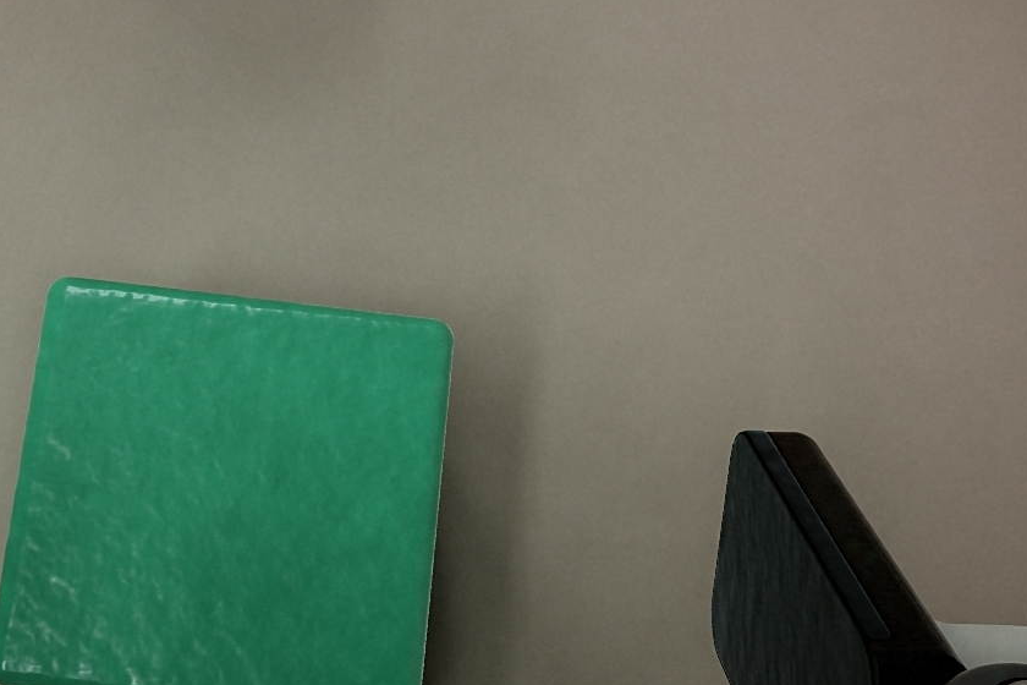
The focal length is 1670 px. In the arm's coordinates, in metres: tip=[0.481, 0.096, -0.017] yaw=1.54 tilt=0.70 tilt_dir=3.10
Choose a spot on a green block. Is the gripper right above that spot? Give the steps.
Green block: pixel (149, 549)
Going straight down, the gripper lands at: (245, 529)
Gap right in the picture ≈ -0.011 m
Gap up in the picture ≈ -0.003 m
Picture right, in the arm's axes = (cos(yaw), sin(yaw)) = (cos(1.54), sin(1.54)) = (0.031, 1.000)
Picture up, in the arm's axes = (-sin(yaw), cos(yaw)) = (-1.000, 0.031)
Move = gap right × picture right + gap up × picture up = -0.011 × (0.031, 1.000) + (-0.003) × (-1.000, 0.031) = (0.003, -0.011) m
New position = tip + move = (0.481, 0.096) + (0.003, -0.011) = (0.484, 0.085) m
Distance to move = √(0.003² + (-0.011)²) = 0.011 m
Lined up (within 0.02 m)? 0.011 < 0.02, so yes
